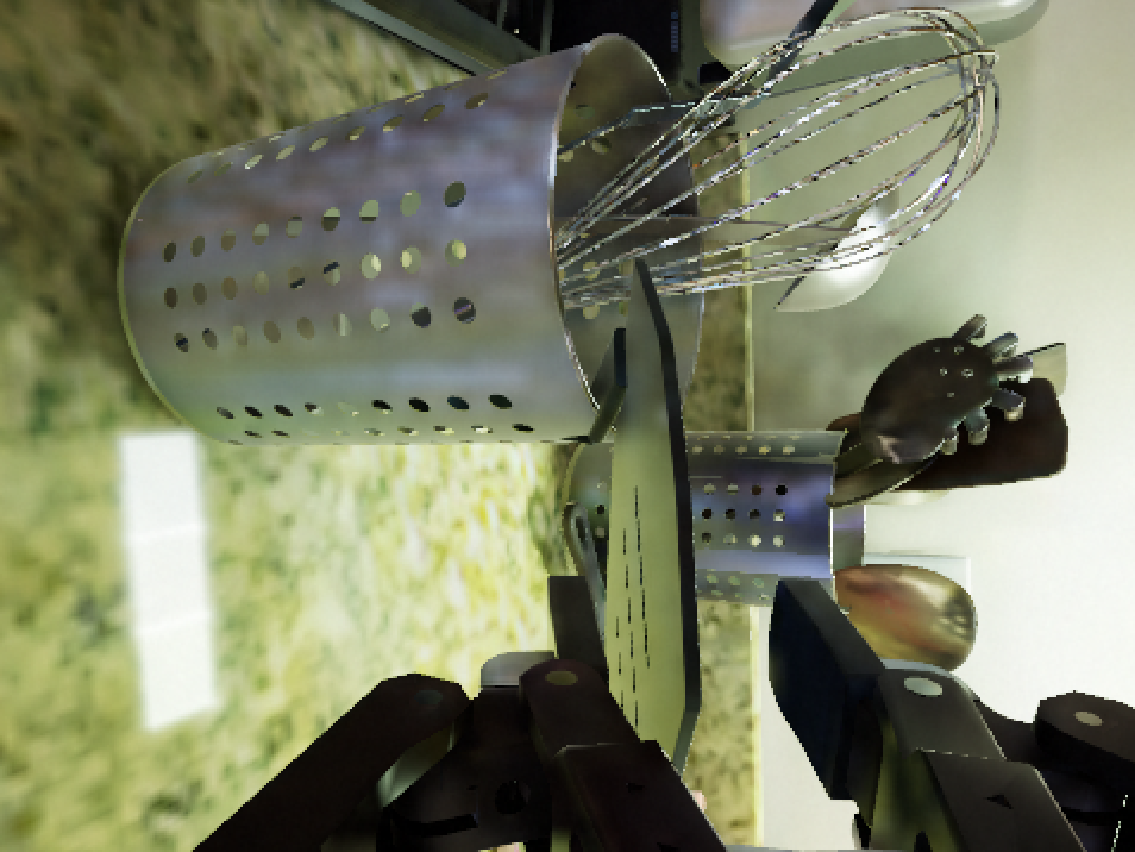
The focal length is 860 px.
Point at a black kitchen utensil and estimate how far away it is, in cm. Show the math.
Position in the image: (938, 377)
Endpoints: (900, 354), (951, 453)
Size in the image = √((951 - 900)² + (453 - 354)²) = 111 px
Physical size ≈ 6.4 cm
Depth = focal length · physical size / size in the image = 860 · 6.4 / 111 = 49.6 cm
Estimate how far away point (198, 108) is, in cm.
34.7
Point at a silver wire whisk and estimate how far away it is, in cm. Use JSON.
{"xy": [957, 67], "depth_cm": 28.3}
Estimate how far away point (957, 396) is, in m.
0.471
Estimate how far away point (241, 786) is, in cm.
37.2
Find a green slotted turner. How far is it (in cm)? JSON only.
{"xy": [660, 531], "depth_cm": 16.2}
